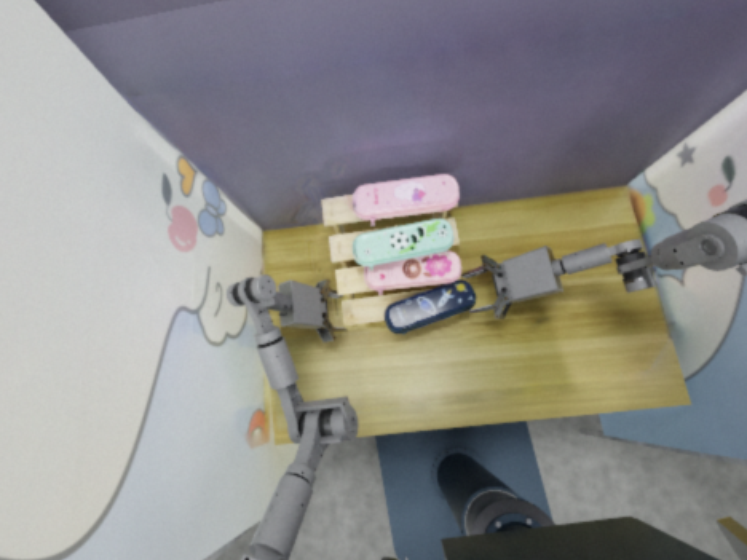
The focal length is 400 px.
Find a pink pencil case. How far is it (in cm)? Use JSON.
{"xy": [395, 203], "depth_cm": 82.7}
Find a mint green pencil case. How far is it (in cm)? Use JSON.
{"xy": [430, 232], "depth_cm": 86.4}
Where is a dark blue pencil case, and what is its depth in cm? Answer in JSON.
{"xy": [462, 291], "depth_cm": 94.3}
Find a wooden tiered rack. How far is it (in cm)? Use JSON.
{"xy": [337, 212], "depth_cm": 88.8}
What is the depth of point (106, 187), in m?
0.617
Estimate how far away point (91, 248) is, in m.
0.581
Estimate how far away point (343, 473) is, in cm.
166.9
